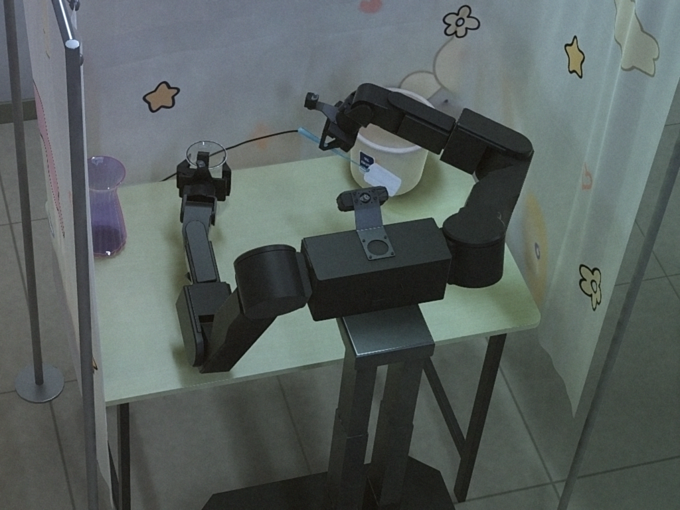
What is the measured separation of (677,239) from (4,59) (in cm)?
204.9

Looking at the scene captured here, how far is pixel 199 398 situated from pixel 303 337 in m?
0.868

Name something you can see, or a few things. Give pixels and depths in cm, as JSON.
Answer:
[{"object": "sponge cup brush", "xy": [378, 172], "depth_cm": 356.1}]

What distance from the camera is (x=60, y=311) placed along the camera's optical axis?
14.684 feet

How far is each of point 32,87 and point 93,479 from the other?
1.962 metres

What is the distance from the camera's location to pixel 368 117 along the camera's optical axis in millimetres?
3421

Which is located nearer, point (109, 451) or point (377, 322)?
point (377, 322)

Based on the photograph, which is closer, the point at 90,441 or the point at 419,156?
the point at 90,441

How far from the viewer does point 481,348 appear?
4.513 meters

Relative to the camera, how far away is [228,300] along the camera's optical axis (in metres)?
3.148

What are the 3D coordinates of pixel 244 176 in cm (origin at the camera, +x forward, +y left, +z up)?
(383.9, 22.3, 18.3)

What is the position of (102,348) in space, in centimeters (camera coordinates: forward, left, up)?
(345.6, 50.0, -19.8)

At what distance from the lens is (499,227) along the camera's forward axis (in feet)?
10.180

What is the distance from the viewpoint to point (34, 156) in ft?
15.986

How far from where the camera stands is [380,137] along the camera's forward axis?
12.837 ft

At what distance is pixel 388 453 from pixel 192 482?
97.9 cm

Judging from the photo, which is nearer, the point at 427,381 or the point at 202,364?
the point at 202,364

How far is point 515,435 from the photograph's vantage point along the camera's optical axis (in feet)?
14.179
